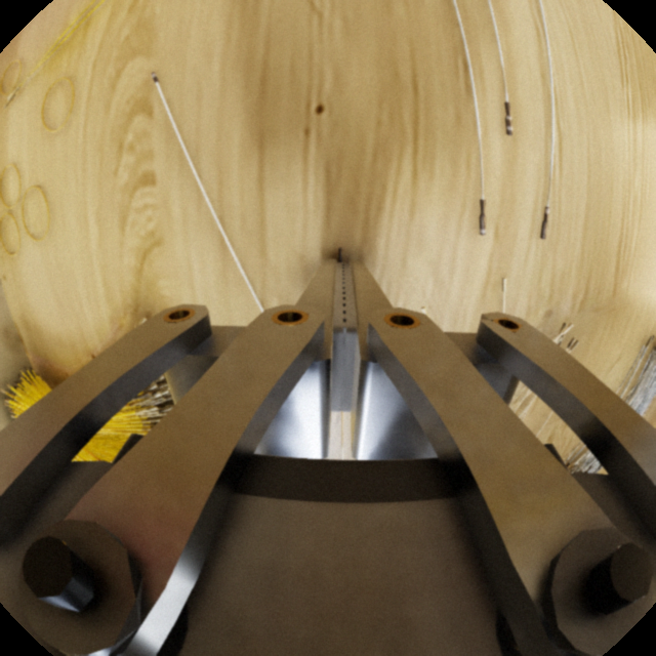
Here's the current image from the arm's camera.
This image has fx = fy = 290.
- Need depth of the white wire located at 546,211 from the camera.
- about 3.5 in
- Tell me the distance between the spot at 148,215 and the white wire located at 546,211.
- about 6.3 in
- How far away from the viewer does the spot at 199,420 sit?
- about 1.0 in
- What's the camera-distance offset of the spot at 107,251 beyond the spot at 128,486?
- about 3.4 in
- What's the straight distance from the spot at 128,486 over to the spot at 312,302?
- about 2.1 in
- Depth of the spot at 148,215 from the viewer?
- about 3.8 in
